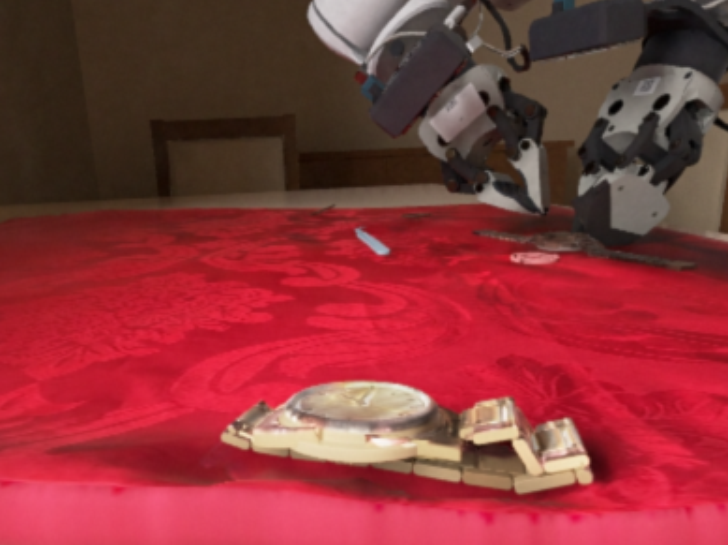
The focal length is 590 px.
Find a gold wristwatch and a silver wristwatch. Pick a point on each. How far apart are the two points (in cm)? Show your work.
Gold wristwatch: at (392, 441), depth ≈ 12.9 cm
Silver wristwatch: at (567, 240), depth ≈ 41.6 cm
Offset across the image ≈ 18.6 cm
Depth offset = 41.6 − 12.9 = 28.7 cm
Total distance = √(offset across the image² + depth offset²) = √(18.6² + 28.7²) = 34.2 cm
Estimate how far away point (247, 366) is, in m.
0.231
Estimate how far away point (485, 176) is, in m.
0.442
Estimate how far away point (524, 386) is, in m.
0.196
